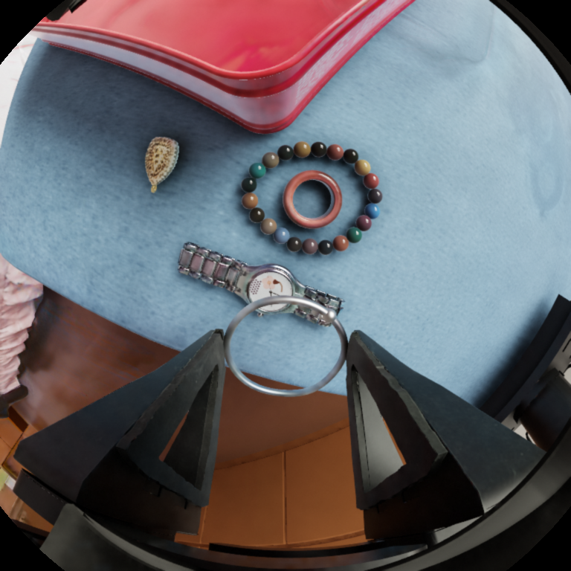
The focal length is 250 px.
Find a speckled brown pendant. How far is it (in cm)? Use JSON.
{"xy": [159, 163], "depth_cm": 10.4}
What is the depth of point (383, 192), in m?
0.12
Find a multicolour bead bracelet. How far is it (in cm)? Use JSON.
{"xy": [326, 247], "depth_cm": 12.2}
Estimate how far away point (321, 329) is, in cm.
15.1
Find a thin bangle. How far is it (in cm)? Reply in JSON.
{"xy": [331, 315], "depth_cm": 8.7}
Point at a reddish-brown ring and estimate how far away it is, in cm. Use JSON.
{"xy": [326, 179], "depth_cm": 10.9}
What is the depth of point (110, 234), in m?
0.12
